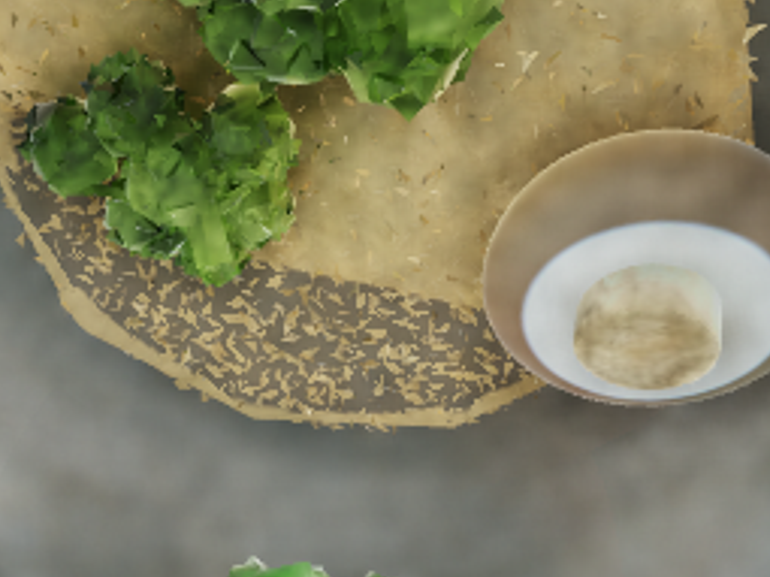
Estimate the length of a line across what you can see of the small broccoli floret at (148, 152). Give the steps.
Real span ≈ 5.0 cm
Edges: (33, 106), (292, 209)
Apparent span = √((292 − 33)² + (209 − 106)²) = 279 px
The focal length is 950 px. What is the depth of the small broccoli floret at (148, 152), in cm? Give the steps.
Depth = focal length × real span ÷ apparent span = 950 × 5.0 ÷ 279 = 17.0 cm
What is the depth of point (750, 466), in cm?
18.5
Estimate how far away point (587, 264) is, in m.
0.159
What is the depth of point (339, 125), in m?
0.178
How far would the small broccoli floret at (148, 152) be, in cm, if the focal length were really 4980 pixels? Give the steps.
Depth = focal length × real span ÷ apparent span = 4980 × 5.0 ÷ 279 = 89.2 cm
